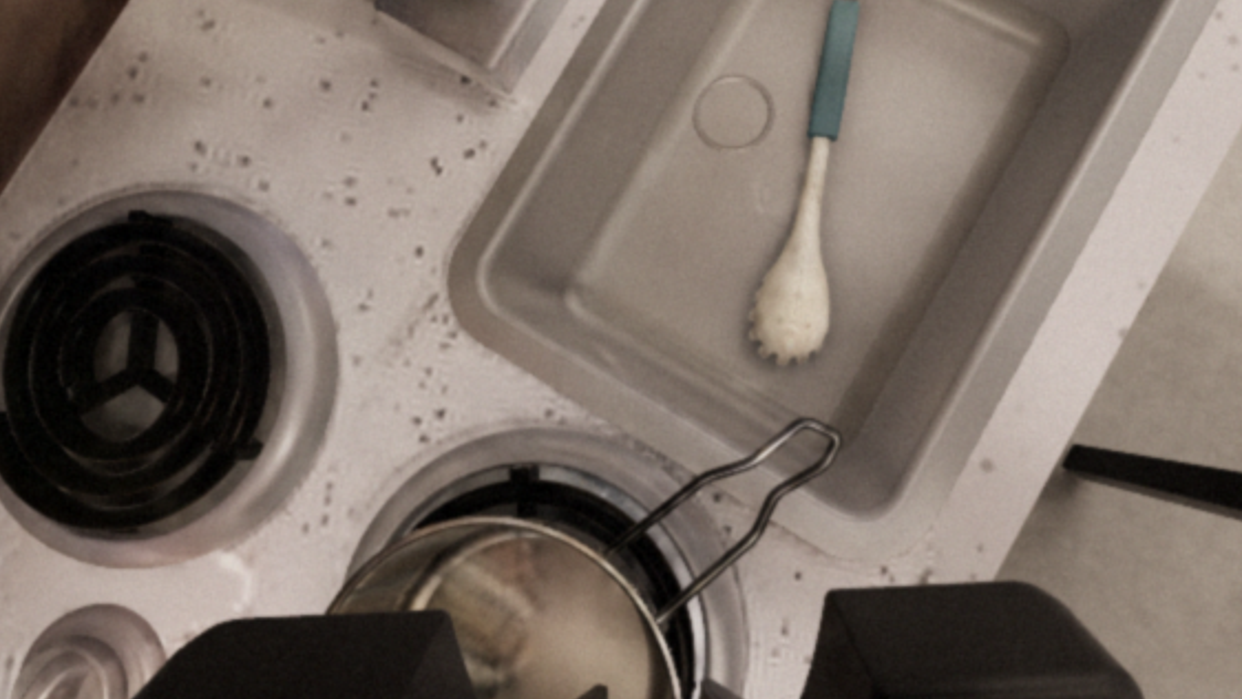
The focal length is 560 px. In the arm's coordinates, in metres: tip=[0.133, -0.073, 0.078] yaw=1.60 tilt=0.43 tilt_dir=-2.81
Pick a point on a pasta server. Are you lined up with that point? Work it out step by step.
Pasta server: pixel (801, 282)
Where the gripper would land: (664, 656)
Offset right in the picture ≈ 0.053 m
Offset up in the picture ≈ 0.120 m
Picture right, in the arm's axes = (cos(yaw), sin(yaw)) = (cos(1.60), sin(1.60)) = (-0.029, 1.000)
Picture up, in the arm's axes = (-sin(yaw), cos(yaw)) = (-1.000, -0.029)
Move = offset right × picture right + offset up × picture up = 0.053 × (-0.029, 1.000) + 0.120 × (-1.000, -0.029) = (-0.122, 0.050) m
Goal = tip + move = (0.133, -0.073) + (-0.122, 0.050) = (0.011, -0.023) m
Length of the move = √((-0.122)² + 0.050²) = 0.132 m
Lined up (within 0.02 m)? 0.132 ≥ 0.02, so no
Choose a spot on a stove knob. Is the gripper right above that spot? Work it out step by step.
Stove knob: pixel (62, 686)
Where the gripper would land: (664, 656)
Offset right in the picture ≈ -0.194 m
Offset up in the picture ≈ -0.013 m
Picture right, in the arm's axes = (cos(yaw), sin(yaw)) = (cos(1.60), sin(1.60)) = (-0.029, 1.000)
Picture up, in the arm's axes = (-sin(yaw), cos(yaw)) = (-1.000, -0.029)
Move = offset right × picture right + offset up × picture up = -0.194 × (-0.029, 1.000) + (-0.013) × (-1.000, -0.029) = (0.019, -0.194) m
Goal = tip + move = (0.133, -0.073) + (0.019, -0.194) = (0.152, -0.267) m
Length of the move = √(0.019² + (-0.194)²) = 0.195 m
Lined up (within 0.02 m)? 0.195 ≥ 0.02, so no
